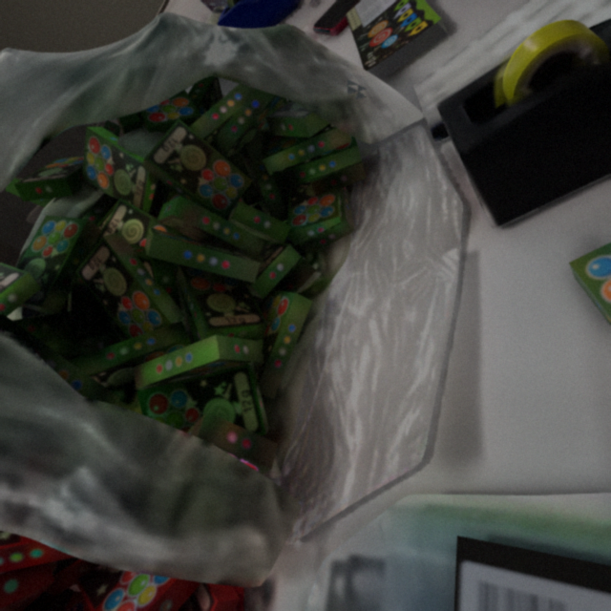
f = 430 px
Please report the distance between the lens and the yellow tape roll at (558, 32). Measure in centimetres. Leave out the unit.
21.2

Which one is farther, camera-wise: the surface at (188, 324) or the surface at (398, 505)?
surface at (188, 324)

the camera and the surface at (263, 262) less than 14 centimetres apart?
No.

